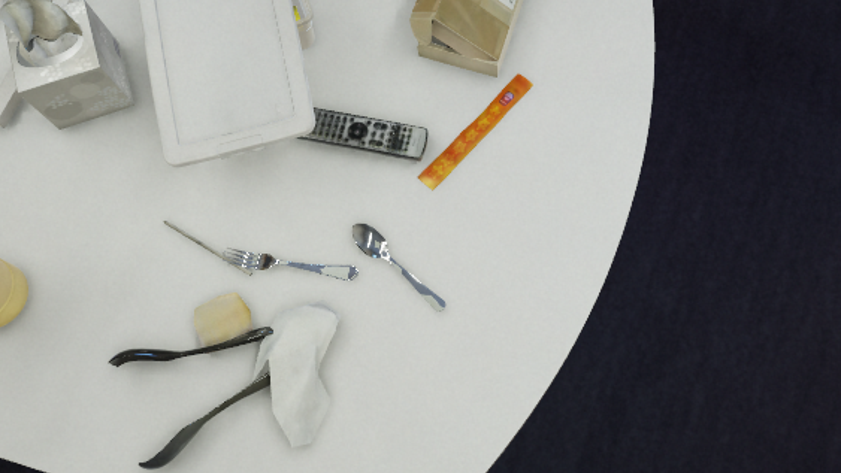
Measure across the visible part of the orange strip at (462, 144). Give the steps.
Actual size ≈ 22.0 cm
Edges: (424, 184), (526, 79)
Apparent size = sqrt((526 - 424)^2 + (184 - 79)^2) = 146 px
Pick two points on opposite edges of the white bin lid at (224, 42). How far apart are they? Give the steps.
Actual size ≈ 20.7 cm
Edges: (146, 59), (297, 28)
Apparent size = sqrt((297 - 146)^2 + (59 - 28)^2) = 154 px
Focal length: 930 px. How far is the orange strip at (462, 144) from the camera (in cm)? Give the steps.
Distance from the camera = focal length * actual size / apparent size = 930 * 22.0 / 146 = 140.1 cm
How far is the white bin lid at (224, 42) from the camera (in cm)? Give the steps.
Distance from the camera = focal length * actual size / apparent size = 930 * 20.7 / 154 = 125.0 cm
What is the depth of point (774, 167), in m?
2.15
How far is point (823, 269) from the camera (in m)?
2.06
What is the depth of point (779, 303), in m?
2.03
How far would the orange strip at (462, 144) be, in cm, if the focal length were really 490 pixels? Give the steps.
Distance from the camera = focal length * actual size / apparent size = 490 * 22.0 / 146 = 73.8 cm
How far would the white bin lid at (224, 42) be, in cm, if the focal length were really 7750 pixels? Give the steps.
Distance from the camera = focal length * actual size / apparent size = 7750 * 20.7 / 154 = 1041.7 cm
